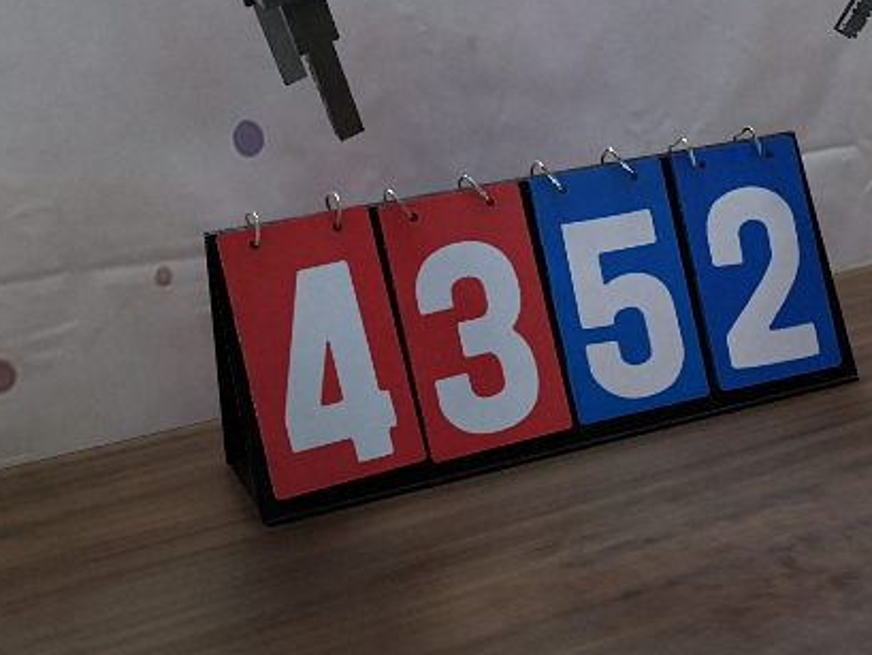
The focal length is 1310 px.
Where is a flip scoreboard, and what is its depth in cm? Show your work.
Location: (730, 308)
Edge pixels: (217, 380), (820, 230)
Apparent size = √((820 - 217)² + (380 - 230)²) = 621 px
Real size ≈ 36.2 cm
Depth = focal length · real size / apparent size = 1310 · 36.2 / 621 = 76.4 cm
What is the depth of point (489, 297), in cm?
70.7
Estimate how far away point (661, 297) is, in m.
0.738
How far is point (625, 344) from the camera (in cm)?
72.8
